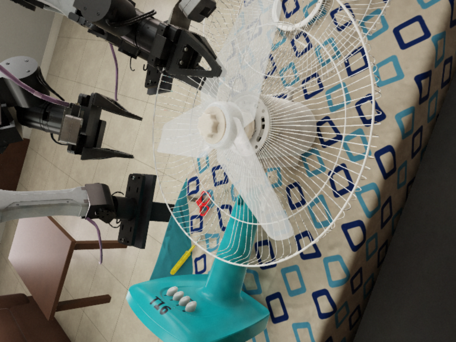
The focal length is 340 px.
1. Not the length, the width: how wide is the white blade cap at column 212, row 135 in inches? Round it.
2 inches
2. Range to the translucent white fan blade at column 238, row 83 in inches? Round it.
20 inches
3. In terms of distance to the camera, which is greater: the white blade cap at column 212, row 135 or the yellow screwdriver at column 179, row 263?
The yellow screwdriver
